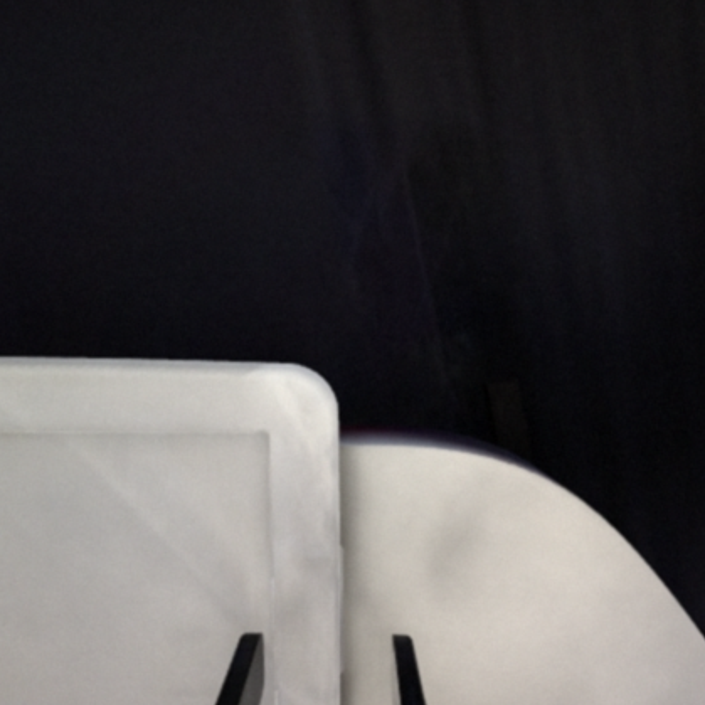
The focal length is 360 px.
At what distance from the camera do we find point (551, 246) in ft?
2.897

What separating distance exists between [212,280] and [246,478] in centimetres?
82.3

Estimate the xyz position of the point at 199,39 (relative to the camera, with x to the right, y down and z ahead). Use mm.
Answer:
(-339, -682, 837)

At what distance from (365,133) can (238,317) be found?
20.29 inches

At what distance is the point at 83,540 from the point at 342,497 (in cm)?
9.9

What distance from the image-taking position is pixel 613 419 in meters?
0.912

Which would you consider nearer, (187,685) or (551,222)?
(187,685)

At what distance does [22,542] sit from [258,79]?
98.8 cm

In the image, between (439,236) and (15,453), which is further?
(439,236)

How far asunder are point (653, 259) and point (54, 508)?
1165 millimetres

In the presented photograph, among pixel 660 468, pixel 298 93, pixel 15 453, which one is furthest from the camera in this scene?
pixel 660 468

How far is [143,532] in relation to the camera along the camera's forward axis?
13.0cm

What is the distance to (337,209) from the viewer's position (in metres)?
0.865

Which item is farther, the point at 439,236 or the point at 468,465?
the point at 439,236

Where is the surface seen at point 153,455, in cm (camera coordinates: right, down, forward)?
(-7.3, 3.8, 12.8)

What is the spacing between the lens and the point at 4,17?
2.705 ft

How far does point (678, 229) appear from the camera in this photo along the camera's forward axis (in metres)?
0.888

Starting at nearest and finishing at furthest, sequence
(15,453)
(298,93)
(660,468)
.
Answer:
(15,453)
(298,93)
(660,468)

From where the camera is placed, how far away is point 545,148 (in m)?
0.870

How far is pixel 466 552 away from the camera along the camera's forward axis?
139 millimetres

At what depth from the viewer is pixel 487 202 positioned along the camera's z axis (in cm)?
87.3

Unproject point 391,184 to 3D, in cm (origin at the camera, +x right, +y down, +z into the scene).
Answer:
(8.8, -38.6, 86.5)

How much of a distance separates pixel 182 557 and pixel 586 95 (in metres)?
1.152
